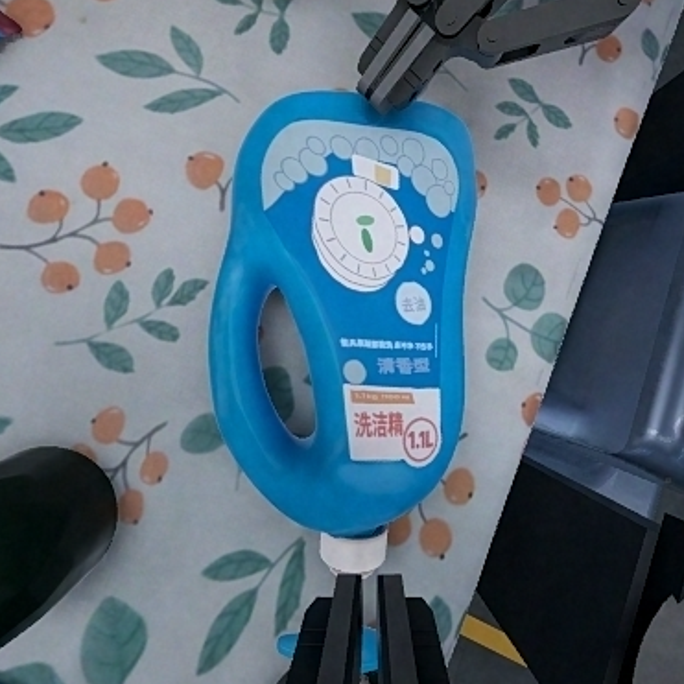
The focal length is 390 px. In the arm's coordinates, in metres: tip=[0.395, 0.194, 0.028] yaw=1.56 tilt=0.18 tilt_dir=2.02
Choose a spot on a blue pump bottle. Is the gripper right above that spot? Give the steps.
Blue pump bottle: pixel (384, 268)
Where the gripper would land: (344, 507)
Error right in the image ~ 0.019 m
Error up in the image ~ 0.110 m
Image right, in the arm's axes = (cos(yaw), sin(yaw)) = (cos(1.56), sin(1.56)) = (0.011, 1.000)
Image up, in the arm's axes = (-sin(yaw), cos(yaw)) = (-1.000, 0.011)
Move = error right * image right + error up * image up = 0.019 * (0.011, 1.000) + 0.110 * (-1.000, 0.011) = (-0.110, 0.020) m
Target = tip + move = (0.395, 0.194) + (-0.110, 0.020) = (0.285, 0.214) m
Distance to move = sqrt((-0.110)**2 + 0.020**2) = 0.112 m
Lined up (within 0.02 m)? 0.112 >= 0.02, so no
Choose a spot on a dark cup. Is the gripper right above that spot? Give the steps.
Dark cup: pixel (24, 542)
Where the gripper would land: (344, 507)
Error right in the image ~ -0.132 m
Error up in the image ~ -0.007 m
Image right, in the arm's axes = (cos(yaw), sin(yaw)) = (cos(1.56), sin(1.56)) = (0.011, 1.000)
Image up, in the arm's axes = (-sin(yaw), cos(yaw)) = (-1.000, 0.011)
Move = error right * image right + error up * image up = -0.132 * (0.011, 1.000) + (-0.007) * (-1.000, 0.011) = (0.006, -0.132) m
Target = tip + move = (0.395, 0.194) + (0.006, -0.132) = (0.401, 0.062) m
Distance to move = sqrt(0.006**2 + (-0.132)**2) = 0.132 m
Lined up (within 0.02 m)? 0.132 >= 0.02, so no
